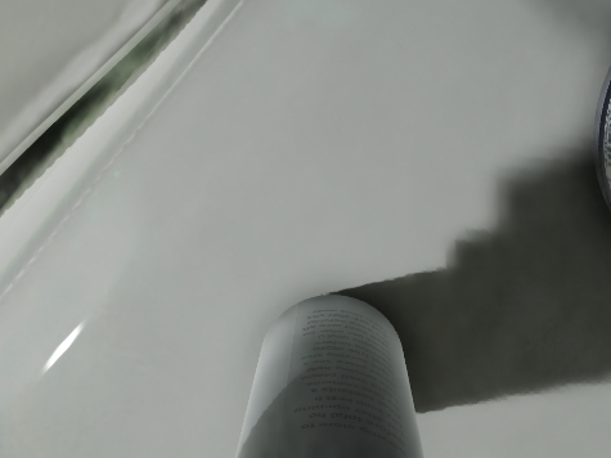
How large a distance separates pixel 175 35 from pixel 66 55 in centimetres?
3.2

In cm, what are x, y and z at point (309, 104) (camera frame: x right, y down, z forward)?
(0.1, -3.2, 19.2)

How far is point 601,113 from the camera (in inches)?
7.28

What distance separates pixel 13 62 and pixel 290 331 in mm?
114

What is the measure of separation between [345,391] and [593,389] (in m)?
0.097

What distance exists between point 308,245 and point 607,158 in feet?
0.262

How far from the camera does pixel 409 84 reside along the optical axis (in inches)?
7.48

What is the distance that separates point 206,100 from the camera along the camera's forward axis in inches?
7.78

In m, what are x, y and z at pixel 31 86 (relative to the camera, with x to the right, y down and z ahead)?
(-0.078, -0.040, 0.217)

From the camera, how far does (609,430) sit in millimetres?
211

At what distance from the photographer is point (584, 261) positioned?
200mm

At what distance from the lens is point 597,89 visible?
18.8 centimetres

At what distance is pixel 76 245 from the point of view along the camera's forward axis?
20.9 centimetres

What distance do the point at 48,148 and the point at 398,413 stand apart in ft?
0.509

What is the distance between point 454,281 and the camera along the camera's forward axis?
20.2cm

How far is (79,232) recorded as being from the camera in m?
0.209

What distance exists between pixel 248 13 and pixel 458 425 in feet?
0.422

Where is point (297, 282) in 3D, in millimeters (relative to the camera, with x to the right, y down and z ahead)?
(-2, 15, 204)
